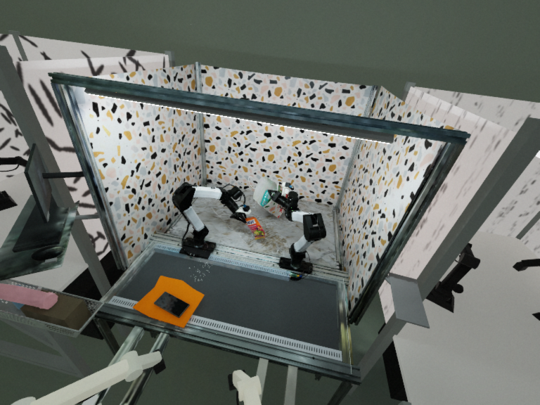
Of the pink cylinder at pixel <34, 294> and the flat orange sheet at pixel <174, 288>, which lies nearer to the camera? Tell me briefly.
Closer: the pink cylinder
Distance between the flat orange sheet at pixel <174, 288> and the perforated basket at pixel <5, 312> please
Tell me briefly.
That's roughly 0.62 m.
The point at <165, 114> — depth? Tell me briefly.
Somewhere near 1.46 m.
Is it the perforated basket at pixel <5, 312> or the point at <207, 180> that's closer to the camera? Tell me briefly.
It's the perforated basket at pixel <5, 312>.
